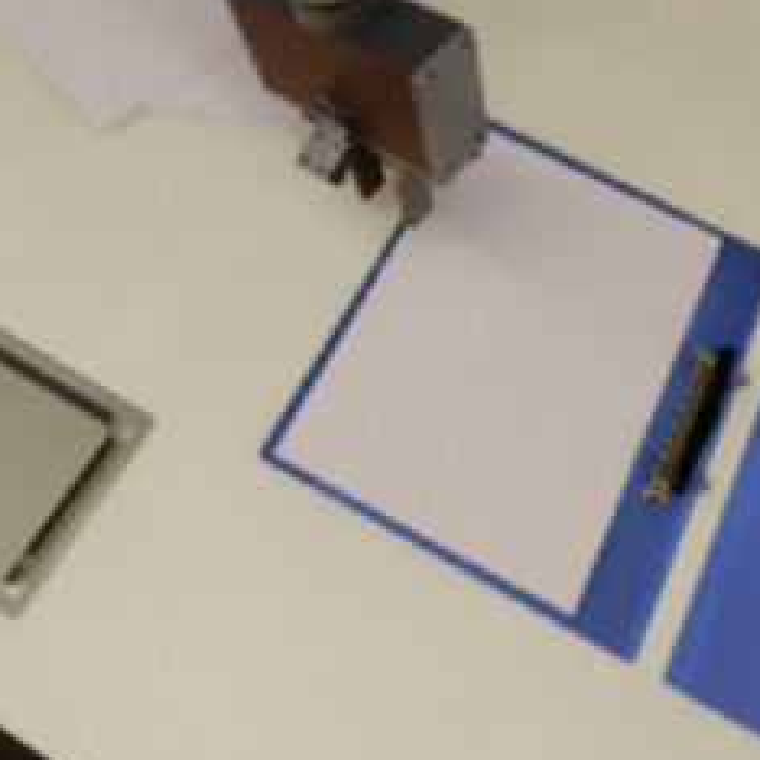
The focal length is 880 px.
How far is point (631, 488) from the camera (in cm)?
57.2
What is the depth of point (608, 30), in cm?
73.4
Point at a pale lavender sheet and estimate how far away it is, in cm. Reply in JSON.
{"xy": [547, 336], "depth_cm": 60.9}
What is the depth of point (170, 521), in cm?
54.2
